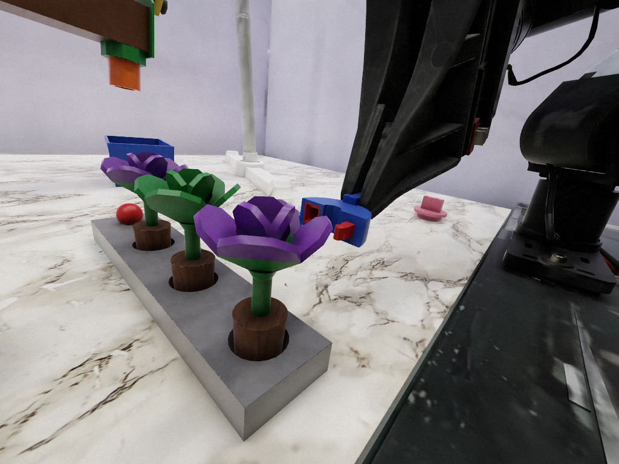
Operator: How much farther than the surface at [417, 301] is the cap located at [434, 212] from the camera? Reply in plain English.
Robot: Around 19.1 cm deeper.
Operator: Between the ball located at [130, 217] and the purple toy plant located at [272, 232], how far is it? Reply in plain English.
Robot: Straight line: 17.1 cm.
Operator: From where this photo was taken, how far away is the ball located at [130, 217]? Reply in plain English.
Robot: Looks like 20.6 cm.
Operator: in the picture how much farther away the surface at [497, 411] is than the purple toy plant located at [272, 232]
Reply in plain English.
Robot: Looks like 2.5 cm.
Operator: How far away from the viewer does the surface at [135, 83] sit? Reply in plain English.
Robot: The camera is 36.1 cm from the surface at [135, 83].
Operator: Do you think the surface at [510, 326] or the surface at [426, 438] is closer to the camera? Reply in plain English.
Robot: The surface at [426, 438], by the look of it.
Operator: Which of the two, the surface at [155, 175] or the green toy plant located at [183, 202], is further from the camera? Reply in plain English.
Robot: It's the surface at [155, 175].
